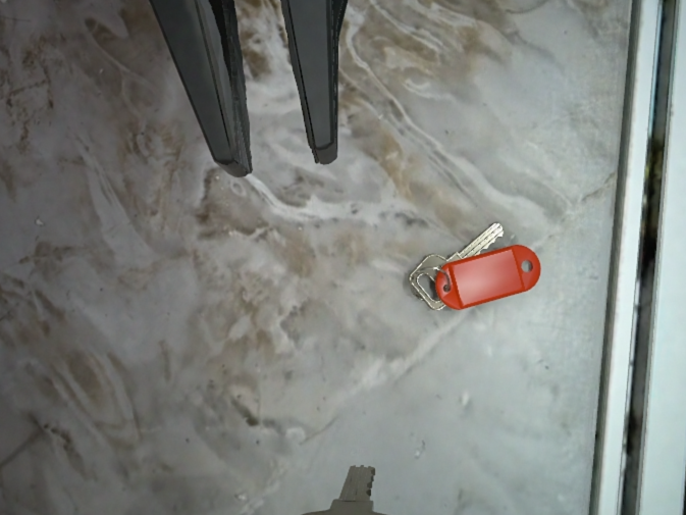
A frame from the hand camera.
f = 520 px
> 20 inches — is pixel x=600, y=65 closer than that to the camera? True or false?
True.
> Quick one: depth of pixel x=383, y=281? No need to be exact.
Along the camera's viewing axis, pixel x=383, y=281 is 9 inches out.
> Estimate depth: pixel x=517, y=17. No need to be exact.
Relative to the camera, pixel x=517, y=17 sits at a depth of 10 inches.
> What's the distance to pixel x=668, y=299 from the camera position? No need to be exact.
Pixel x=668, y=299 is at a depth of 9 inches.
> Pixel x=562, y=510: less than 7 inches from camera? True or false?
False.
